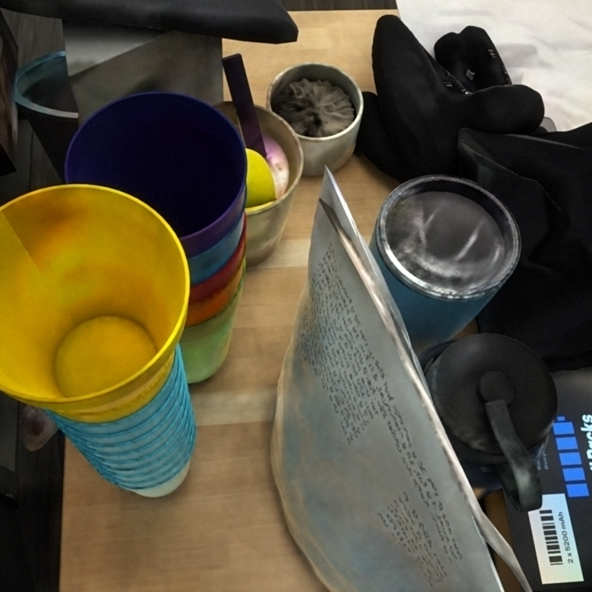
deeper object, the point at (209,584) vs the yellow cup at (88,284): the point at (209,584)
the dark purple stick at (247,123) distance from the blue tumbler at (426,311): 0.199m
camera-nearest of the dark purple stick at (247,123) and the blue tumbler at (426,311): the blue tumbler
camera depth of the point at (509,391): 0.380m
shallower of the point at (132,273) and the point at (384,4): the point at (132,273)
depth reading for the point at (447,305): 0.447m
